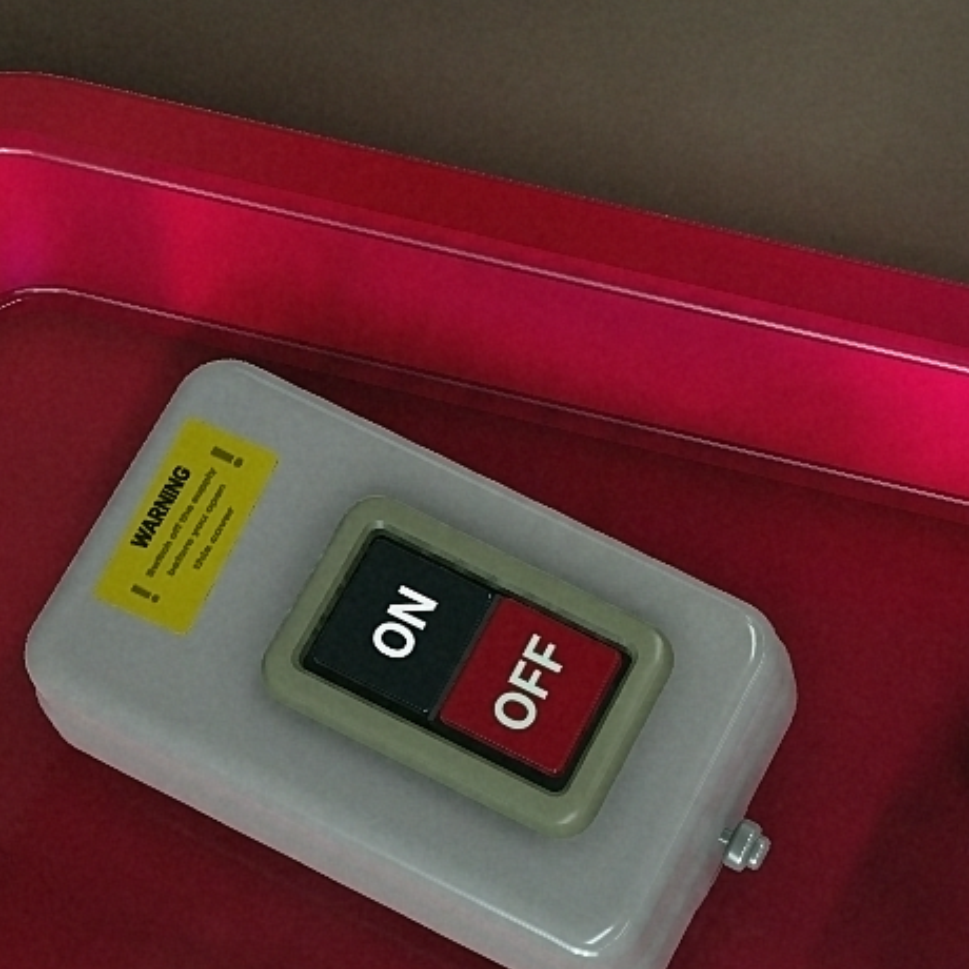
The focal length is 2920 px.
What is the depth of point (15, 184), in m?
0.481
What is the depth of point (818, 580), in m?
0.483
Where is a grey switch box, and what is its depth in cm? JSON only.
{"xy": [538, 691], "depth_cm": 41.8}
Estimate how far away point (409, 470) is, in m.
0.435
